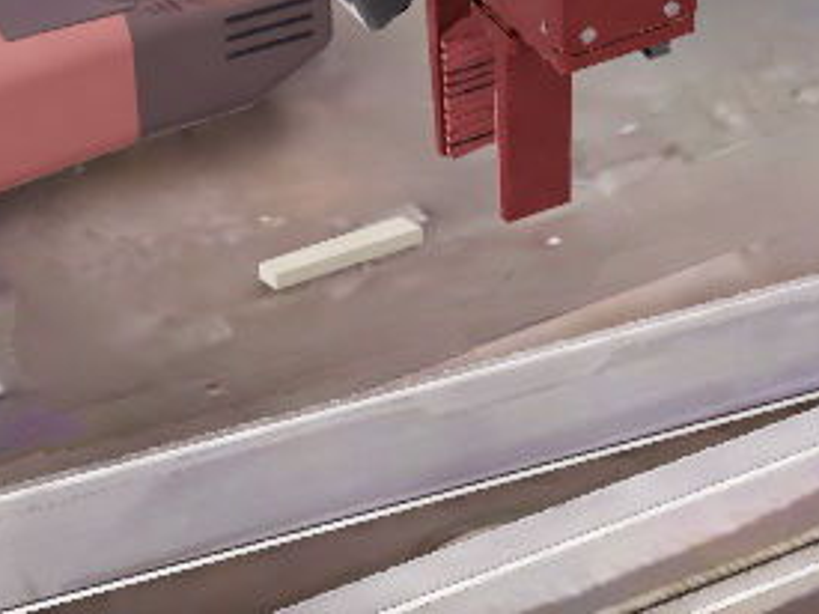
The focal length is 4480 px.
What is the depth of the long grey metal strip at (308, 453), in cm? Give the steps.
Physical size: about 3.9 cm
Endpoints: (297, 409), (329, 530)
Apparent size = sqrt((329 - 297)^2 + (530 - 409)^2) = 125 px
Depth = focal length * physical size / apparent size = 4480 * 3.9 / 125 = 139.8 cm
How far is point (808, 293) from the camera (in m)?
1.36
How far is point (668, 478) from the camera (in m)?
1.32
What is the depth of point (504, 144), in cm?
132.7
